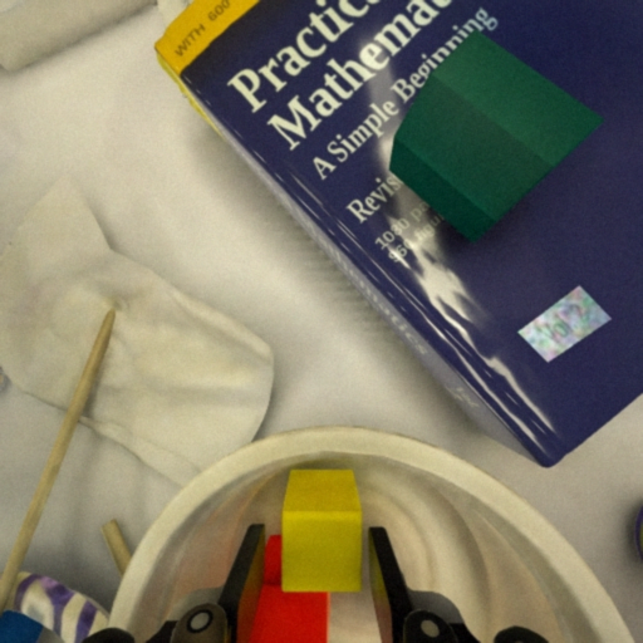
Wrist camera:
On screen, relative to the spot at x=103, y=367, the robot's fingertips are lower.
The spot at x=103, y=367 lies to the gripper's left.
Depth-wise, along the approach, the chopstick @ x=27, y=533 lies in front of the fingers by 13 millimeters.
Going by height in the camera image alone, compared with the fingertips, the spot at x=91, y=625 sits lower.
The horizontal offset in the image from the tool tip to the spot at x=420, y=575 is 47 millimeters right.
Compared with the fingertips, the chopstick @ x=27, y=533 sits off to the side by 129 millimeters left.
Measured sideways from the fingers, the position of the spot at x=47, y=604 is 116 millimeters left.
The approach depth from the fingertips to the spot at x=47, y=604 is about 13 millimeters.
